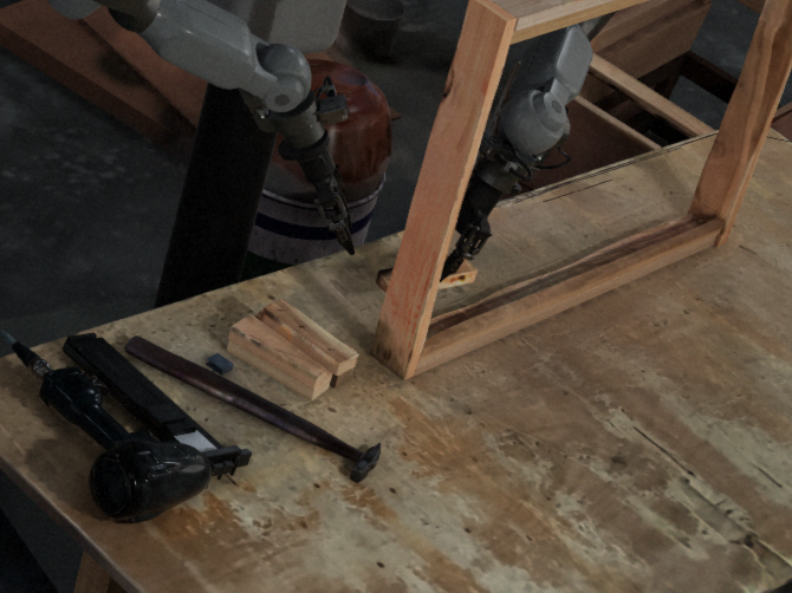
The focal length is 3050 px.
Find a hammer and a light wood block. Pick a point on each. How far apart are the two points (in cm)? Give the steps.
Hammer: pixel (167, 365), depth ≈ 444.0 cm
Light wood block: pixel (312, 341), depth ≈ 448.3 cm
Offset across the image ≈ 21.4 cm
Depth offset = 448.3 − 444.0 = 4.3 cm
Total distance = √(offset across the image² + depth offset²) = √(21.4² + 4.3²) = 21.8 cm
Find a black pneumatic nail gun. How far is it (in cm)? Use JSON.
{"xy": [150, 482], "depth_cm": 410.4}
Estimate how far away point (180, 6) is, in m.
4.350
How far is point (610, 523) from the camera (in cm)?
440.1
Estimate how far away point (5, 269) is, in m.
5.911
